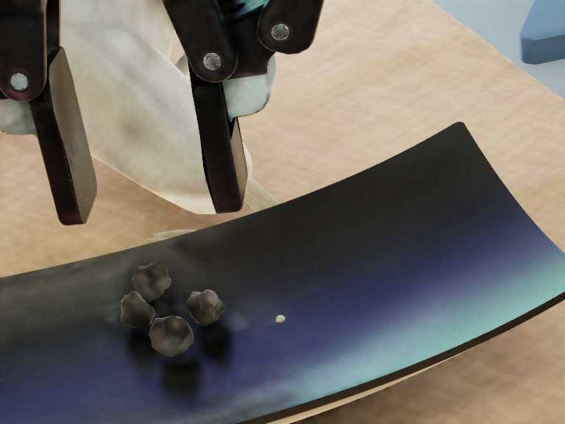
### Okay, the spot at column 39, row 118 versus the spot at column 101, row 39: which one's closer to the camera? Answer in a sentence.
The spot at column 39, row 118 is the nearer one.

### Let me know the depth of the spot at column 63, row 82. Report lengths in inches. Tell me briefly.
19.6 inches or so.

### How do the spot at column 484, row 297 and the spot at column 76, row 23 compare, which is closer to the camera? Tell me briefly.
Closer: the spot at column 484, row 297

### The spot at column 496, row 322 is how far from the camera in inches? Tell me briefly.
Roughly 19.9 inches from the viewpoint.

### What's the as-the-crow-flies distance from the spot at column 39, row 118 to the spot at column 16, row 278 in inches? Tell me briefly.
Somewhere around 3.8 inches.

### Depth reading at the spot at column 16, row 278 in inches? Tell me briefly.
Roughly 22.5 inches.

